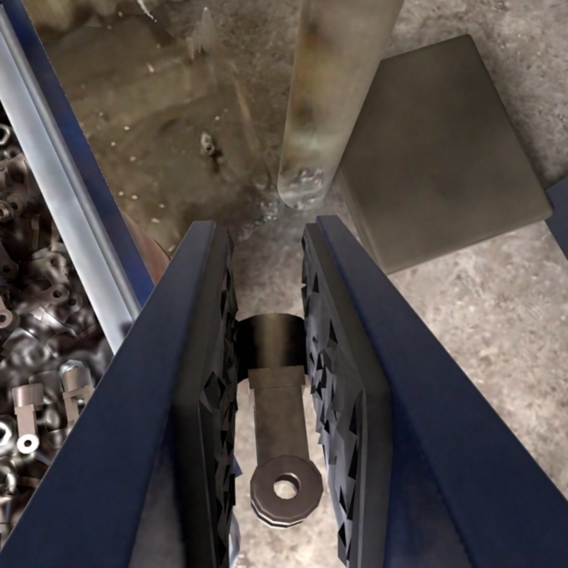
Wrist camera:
distance between the dark metal fitting seen at 283,440 and pixel 320,154:
646 mm
greater camera distance (pixel 101,37, the dark metal fitting seen at 283,440):
Pixel 101,37
distance from camera to pixel 85,537:
27 mm
d(pixel 85,537, pixel 140,58):
1046 mm
pixel 543,326 camera depth:
903 mm
Euclidean distance pixel 539,351 to pixel 481,154:
354 mm
closest to lens, pixel 481,154 or pixel 320,154:
Pixel 320,154
distance between pixel 543,326 and pixel 101,37:
944 mm
